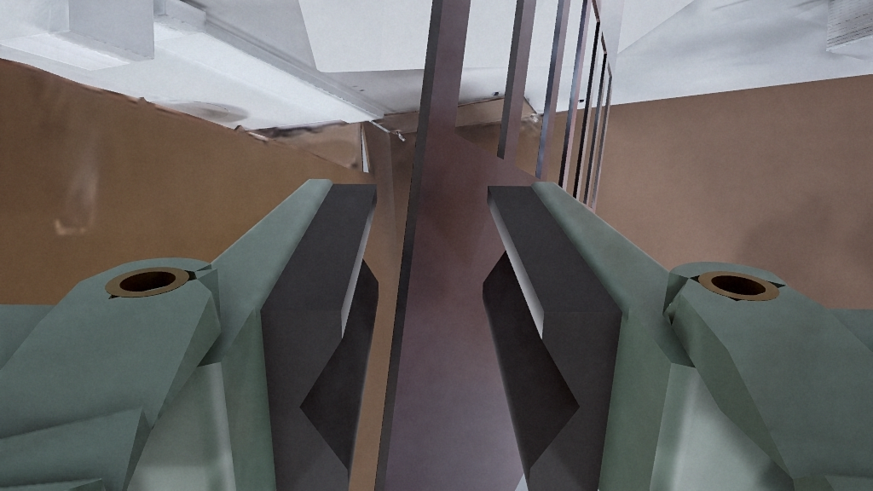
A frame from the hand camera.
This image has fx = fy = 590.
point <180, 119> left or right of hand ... Left
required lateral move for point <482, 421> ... Right
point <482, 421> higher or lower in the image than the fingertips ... Lower
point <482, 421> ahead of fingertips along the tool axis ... 2 centimetres
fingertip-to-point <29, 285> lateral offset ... 20 centimetres left
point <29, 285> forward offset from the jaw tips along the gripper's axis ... 18 centimetres
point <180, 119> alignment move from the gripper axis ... 16 centimetres left, then 2 centimetres down
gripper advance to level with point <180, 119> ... 31 centimetres
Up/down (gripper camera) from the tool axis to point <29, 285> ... Down
